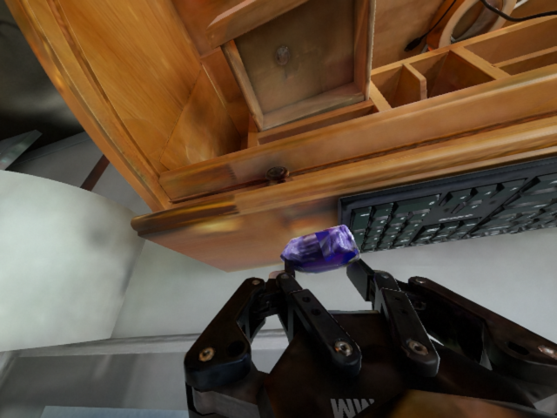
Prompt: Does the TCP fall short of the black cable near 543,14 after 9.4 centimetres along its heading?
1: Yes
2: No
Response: 2

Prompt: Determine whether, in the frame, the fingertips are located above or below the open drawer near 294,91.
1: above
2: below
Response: 2

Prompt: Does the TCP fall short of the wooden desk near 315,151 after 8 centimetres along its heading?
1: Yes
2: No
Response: 2

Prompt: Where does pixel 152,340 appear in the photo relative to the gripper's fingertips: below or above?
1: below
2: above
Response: 1

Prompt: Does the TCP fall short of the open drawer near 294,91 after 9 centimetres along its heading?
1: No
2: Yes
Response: 2

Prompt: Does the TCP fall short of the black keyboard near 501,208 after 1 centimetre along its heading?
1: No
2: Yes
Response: 2

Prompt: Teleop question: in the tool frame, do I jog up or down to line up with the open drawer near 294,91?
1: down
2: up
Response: 2

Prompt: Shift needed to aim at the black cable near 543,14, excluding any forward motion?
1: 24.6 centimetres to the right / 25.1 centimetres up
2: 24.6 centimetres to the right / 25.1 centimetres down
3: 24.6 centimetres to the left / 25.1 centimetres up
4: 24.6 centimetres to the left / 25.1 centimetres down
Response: 1

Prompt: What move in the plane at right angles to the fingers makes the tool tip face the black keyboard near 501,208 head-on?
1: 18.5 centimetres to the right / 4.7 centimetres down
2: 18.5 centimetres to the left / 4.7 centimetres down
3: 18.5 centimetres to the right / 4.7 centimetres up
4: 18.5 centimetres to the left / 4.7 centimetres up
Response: 3

